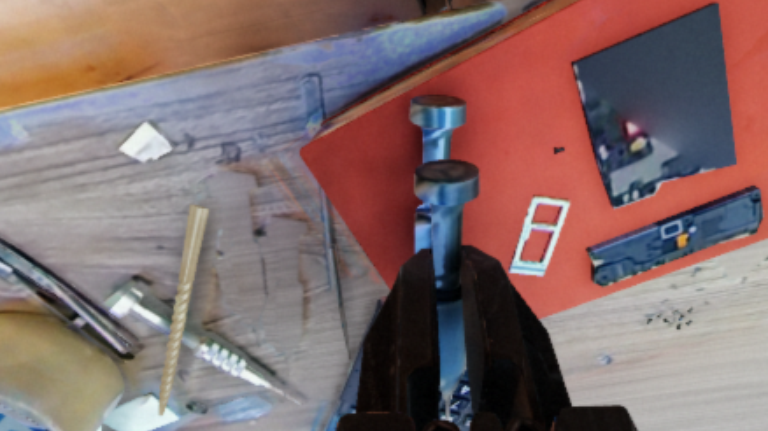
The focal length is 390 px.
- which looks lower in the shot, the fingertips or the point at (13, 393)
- In the shot, the point at (13, 393) appears lower than the fingertips.
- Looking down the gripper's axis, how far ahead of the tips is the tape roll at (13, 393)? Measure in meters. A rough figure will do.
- Still 0.02 m.
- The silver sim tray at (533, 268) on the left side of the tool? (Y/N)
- N
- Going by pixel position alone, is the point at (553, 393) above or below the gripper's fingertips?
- The point at (553, 393) appears below the gripper's fingertips in the photo.
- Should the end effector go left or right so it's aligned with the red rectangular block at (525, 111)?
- Right for the red rectangular block at (525, 111).
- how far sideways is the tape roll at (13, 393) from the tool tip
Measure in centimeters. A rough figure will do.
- Roughly 21 cm to the left.
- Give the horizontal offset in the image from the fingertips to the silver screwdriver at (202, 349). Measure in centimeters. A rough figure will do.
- Approximately 13 cm to the left.
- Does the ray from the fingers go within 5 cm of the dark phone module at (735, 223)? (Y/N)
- N
